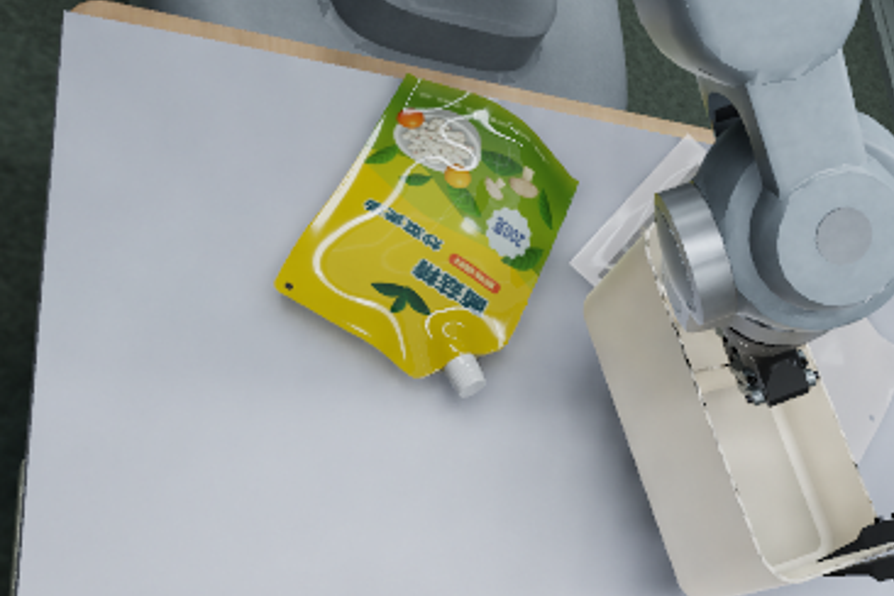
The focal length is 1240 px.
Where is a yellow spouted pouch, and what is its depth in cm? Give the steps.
Pixel: (416, 221)
Opposite edges: (347, 171), (532, 289)
Size in pixels = √((532 − 347)² + (289 − 171)²) = 219 px
Physical size ≈ 14.5 cm
Depth = focal length × physical size / size in pixels = 1240 × 14.5 / 219 = 82.1 cm
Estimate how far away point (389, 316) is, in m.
0.786
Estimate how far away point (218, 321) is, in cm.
73.5
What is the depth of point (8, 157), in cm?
133.0
